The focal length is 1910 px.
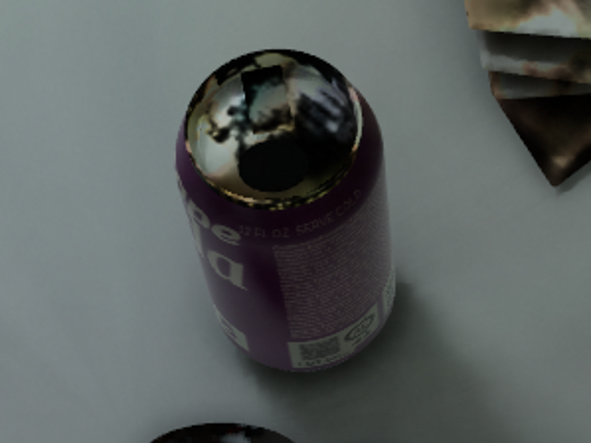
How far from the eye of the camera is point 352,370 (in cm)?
67.6

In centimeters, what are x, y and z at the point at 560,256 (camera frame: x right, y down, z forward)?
(9.5, 1.2, 69.0)

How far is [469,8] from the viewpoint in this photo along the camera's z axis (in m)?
0.709

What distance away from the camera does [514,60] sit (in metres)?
0.703

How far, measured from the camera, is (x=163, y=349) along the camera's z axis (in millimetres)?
686

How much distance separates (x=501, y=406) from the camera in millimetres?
665

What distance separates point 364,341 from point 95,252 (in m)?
0.111

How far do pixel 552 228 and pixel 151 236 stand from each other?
0.147 meters

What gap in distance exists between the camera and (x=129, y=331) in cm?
69.1

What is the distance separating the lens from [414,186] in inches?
27.88

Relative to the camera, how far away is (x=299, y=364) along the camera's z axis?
66.2cm

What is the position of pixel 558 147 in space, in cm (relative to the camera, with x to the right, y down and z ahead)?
(9.7, -2.7, 70.8)

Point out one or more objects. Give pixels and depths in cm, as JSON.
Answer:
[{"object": "purple soda can", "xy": [279, 139], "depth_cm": 58.5}]
